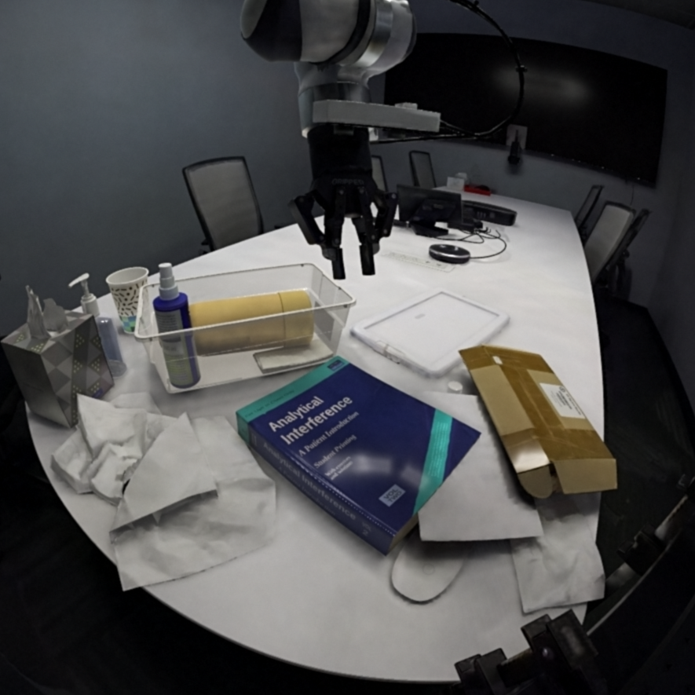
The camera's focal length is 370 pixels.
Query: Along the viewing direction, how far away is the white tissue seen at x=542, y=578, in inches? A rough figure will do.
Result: 12 in
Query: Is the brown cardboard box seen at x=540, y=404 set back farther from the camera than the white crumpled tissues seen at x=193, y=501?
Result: yes
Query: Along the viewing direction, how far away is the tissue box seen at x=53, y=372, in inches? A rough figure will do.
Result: 15 in
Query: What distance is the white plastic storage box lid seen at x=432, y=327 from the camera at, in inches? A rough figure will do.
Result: 29 in
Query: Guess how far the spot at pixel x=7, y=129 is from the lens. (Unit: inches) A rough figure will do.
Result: 36 in
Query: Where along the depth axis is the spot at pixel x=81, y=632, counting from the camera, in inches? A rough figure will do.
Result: 25 in
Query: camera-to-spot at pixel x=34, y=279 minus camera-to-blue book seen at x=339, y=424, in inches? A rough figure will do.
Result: 35 in
